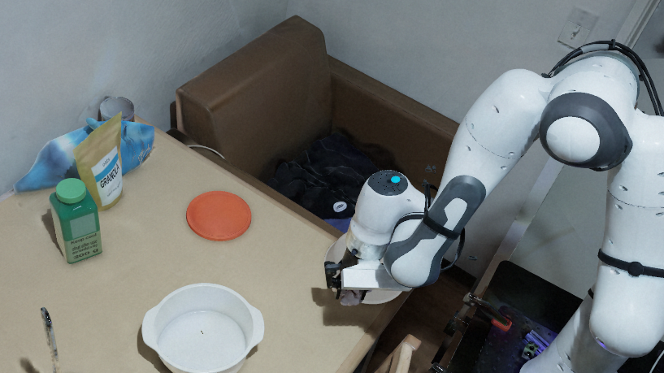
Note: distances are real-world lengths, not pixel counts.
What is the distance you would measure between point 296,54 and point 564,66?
121.4 cm

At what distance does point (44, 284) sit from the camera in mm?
1449

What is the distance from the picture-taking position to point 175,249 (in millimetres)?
1573

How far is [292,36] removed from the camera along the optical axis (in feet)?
7.068

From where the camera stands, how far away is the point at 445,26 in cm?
207.1

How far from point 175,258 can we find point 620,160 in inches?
39.57

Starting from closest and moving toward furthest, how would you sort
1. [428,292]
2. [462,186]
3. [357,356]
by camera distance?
[462,186] → [357,356] → [428,292]

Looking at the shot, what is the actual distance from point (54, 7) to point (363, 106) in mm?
1119

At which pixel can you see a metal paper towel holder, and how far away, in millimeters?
(54, 353), 1112 millimeters

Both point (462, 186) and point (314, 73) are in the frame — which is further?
point (314, 73)

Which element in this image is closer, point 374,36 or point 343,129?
point 374,36

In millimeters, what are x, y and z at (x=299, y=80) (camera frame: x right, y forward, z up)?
(-103, 2161, 338)

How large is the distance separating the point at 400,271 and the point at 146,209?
75.0cm

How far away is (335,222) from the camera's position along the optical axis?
6.419 ft

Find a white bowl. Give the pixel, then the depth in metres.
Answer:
(218, 319), 1.458 metres

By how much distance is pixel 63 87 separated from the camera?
5.298 feet

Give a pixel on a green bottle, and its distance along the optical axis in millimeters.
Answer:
(80, 236), 1447 millimeters

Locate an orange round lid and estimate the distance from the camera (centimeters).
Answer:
(217, 226), 163.3 centimeters

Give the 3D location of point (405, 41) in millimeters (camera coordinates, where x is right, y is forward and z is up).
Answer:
(237, 2182, 463)

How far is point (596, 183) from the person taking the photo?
86.69 inches

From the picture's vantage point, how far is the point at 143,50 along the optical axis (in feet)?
5.930

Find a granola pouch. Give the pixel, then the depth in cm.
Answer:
(93,165), 150.8 cm
